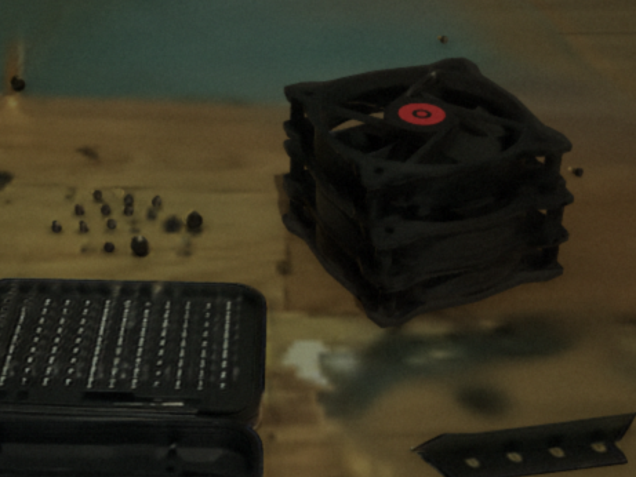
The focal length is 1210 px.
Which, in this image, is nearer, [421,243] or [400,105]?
[421,243]

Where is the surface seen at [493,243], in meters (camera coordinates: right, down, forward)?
(0.093, 0.002, 0.650)

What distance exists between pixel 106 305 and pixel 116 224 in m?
0.10

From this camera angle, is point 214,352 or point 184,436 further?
point 214,352

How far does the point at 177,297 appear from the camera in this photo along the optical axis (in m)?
0.64

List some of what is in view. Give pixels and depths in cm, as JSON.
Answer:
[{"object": "black metal bracket", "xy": [530, 459], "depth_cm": 56.2}, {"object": "black fan", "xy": [415, 171], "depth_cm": 62.0}]

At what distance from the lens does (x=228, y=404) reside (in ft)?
1.85

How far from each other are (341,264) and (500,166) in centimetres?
10.2

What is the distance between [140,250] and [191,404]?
0.485ft

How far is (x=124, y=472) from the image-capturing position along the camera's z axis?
53.6 cm

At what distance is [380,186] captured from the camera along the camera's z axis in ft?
2.01

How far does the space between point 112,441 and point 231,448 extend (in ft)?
0.18

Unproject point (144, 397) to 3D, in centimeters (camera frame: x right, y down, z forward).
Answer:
(-8.1, 7.5, 56.7)

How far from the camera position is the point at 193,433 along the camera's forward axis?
1.829ft

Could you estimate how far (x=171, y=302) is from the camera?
2.069 ft

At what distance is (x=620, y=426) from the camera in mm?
574

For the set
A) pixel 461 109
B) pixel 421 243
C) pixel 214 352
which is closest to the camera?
pixel 214 352

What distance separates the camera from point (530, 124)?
2.189 ft
